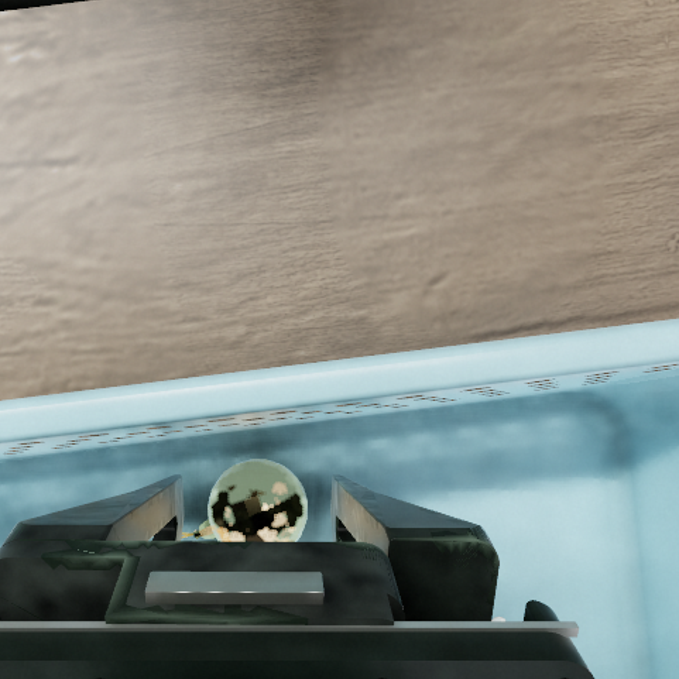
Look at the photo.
**Question:** How much is the distance from the small gold ball ornament at pixel x=253, y=499 to pixel x=545, y=20? Use cm.
**Answer:** 17.8 centimetres

**Question:** Pixel x=292, y=206 — depth? Use cm.
**Answer:** 21.3 centimetres

**Question:** Judge whether the small gold ball ornament at pixel x=253, y=499 lies more than 28 centimetres away from the camera.
**Answer:** no

